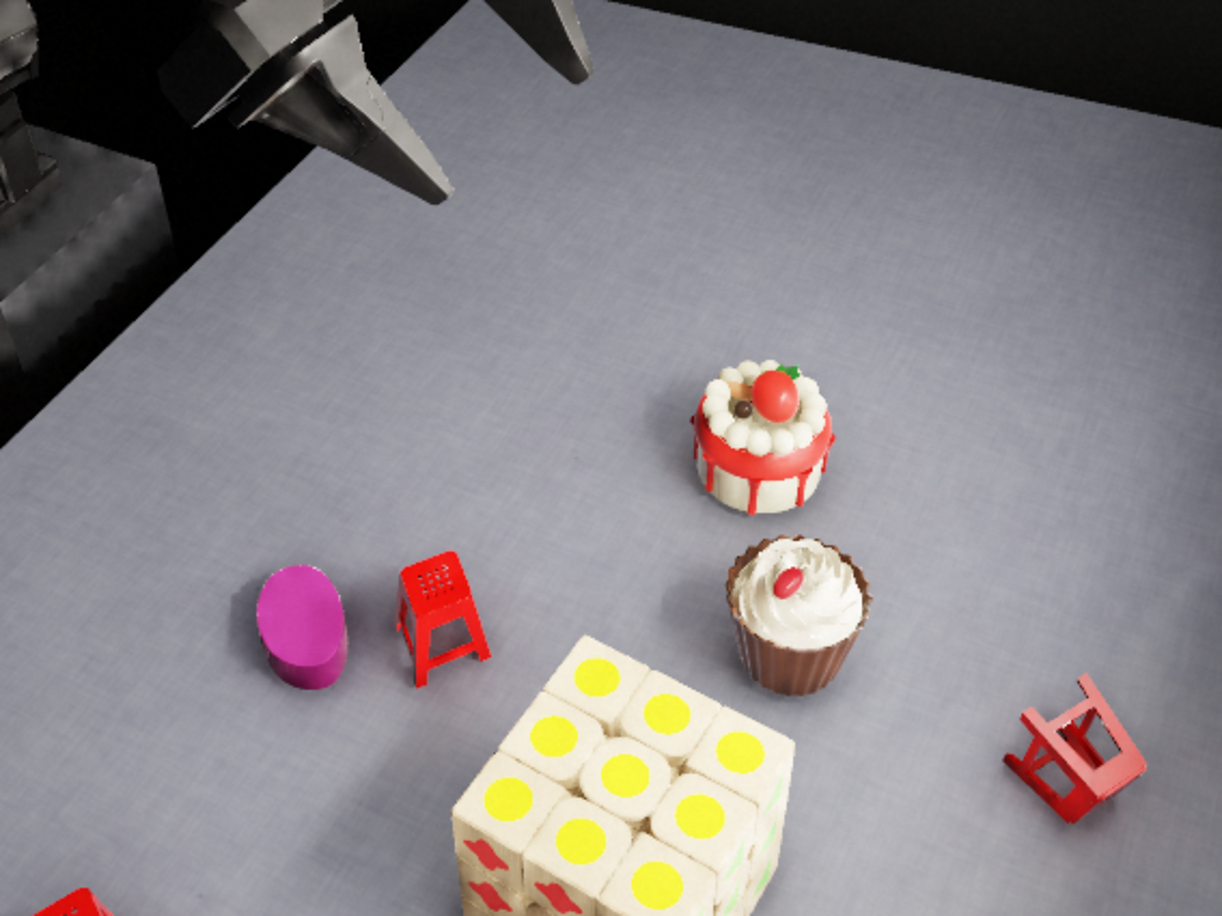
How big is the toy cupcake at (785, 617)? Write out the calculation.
True size ~ 6.5 cm
Opposite edges: (752, 678), (825, 544)
Size in pixels = sqrt((825 - 752)**2 + (678 - 544)**2) = 153 px
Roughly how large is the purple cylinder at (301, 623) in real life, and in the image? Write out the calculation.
True size ~ 5.7 cm
Opposite edges: (290, 567), (314, 689)
Size in pixels = sqrt((314 - 290)**2 + (689 - 567)**2) = 124 px
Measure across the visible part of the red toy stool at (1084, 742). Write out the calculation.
True size ~ 4.4 cm
Opposite edges: (1026, 782), (1118, 721)
Size in pixels = sqrt((1118 - 1026)**2 + (782 - 721)**2) = 110 px
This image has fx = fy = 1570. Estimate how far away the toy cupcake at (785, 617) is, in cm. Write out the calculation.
Distance = focal length * true size / size in pixels = 1570 * 6.5 / 153 = 66.7 cm
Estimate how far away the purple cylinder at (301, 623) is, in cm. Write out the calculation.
Distance = focal length * true size / size in pixels = 1570 * 5.7 / 124 = 72.2 cm
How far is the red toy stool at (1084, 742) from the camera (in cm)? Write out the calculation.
Distance = focal length * true size / size in pixels = 1570 * 4.4 / 110 = 62.8 cm
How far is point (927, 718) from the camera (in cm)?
64.8
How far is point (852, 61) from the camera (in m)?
1.007
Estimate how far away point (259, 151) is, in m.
2.230
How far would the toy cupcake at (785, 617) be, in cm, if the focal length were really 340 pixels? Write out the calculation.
Distance = focal length * true size / size in pixels = 340 * 6.5 / 153 = 14.4 cm
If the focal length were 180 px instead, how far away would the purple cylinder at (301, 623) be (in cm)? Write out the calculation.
Distance = focal length * true size / size in pixels = 180 * 5.7 / 124 = 8.3 cm
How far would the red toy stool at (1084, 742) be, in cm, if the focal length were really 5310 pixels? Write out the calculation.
Distance = focal length * true size / size in pixels = 5310 * 4.4 / 110 = 212.4 cm
